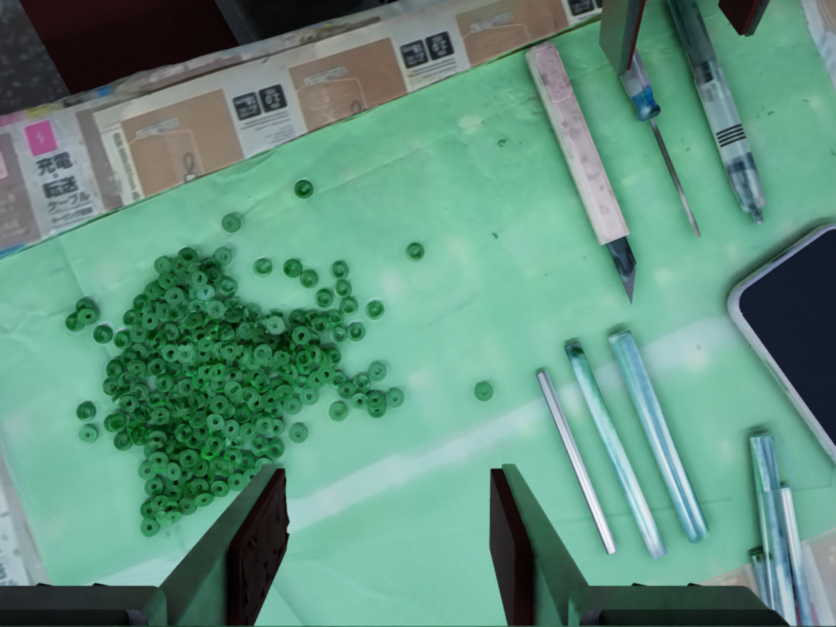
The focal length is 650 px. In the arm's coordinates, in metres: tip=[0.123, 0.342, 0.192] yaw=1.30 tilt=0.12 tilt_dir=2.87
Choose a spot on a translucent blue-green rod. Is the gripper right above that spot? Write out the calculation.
Translucent blue-green rod: at (644, 514)
Spot straight below the gripper: (404, 410)
Gap right in the image ≈ 0.129 m
Gap up in the image ≈ -0.056 m
Image right, in the arm's axes = (cos(yaw), sin(yaw)) = (cos(1.30), sin(1.30)) = (0.267, 0.964)
Image up, in the arm's axes = (-sin(yaw), cos(yaw)) = (-0.964, 0.267)
Move = gap right × image right + gap up × image up = 0.129 × (0.267, 0.964) + (-0.056) × (-0.964, 0.267) = (0.088, 0.109) m
New position = tip + move = (0.123, 0.342) + (0.088, 0.109) = (0.211, 0.451) m
Distance to move = √(0.088² + 0.109²) = 0.140 m
Lined up (within 0.02 m)? 0.140 ≥ 0.02, so no
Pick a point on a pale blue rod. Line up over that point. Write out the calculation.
Pale blue rod: at (798, 564)
Spot straight below the gripper: (404, 410)
Gap right in the image ≈ 0.211 m
Gap up in the image ≈ -0.082 m
Image right, in the arm's axes = (cos(yaw), sin(yaw)) = (cos(1.30), sin(1.30)) = (0.267, 0.964)
Image up, in the arm's axes = (-sin(yaw), cos(yaw)) = (-0.964, 0.267)
Move = gap right × image right + gap up × image up = 0.211 × (0.267, 0.964) + (-0.082) × (-0.964, 0.267) = (0.135, 0.182) m
New position = tip + move = (0.123, 0.342) + (0.135, 0.182) = (0.258, 0.524) m
Distance to move = √(0.135² + 0.182²) = 0.227 m
Lined up to begin with (within 0.02 m)? 0.227 ≥ 0.02, so no
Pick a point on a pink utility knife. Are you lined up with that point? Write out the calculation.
Pink utility knife: at (605, 217)
Spot straight below the gripper: (404, 410)
Gap right in the image ≈ 0.106 m
Gap up in the image ≈ 0.103 m
Image right, in the arm's axes = (cos(yaw), sin(yaw)) = (cos(1.30), sin(1.30)) = (0.267, 0.964)
Image up, in the arm's axes = (-sin(yaw), cos(yaw)) = (-0.964, 0.267)
Move = gap right × image right + gap up × image up = 0.106 × (0.267, 0.964) + 0.103 × (-0.964, 0.267) = (-0.071, 0.130) m
New position = tip + move = (0.123, 0.342) + (-0.071, 0.130) = (0.052, 0.472) m
Distance to move = √((-0.071)² + 0.130²) = 0.148 m
Lined up (within 0.02 m)? 0.148 ≥ 0.02, so no
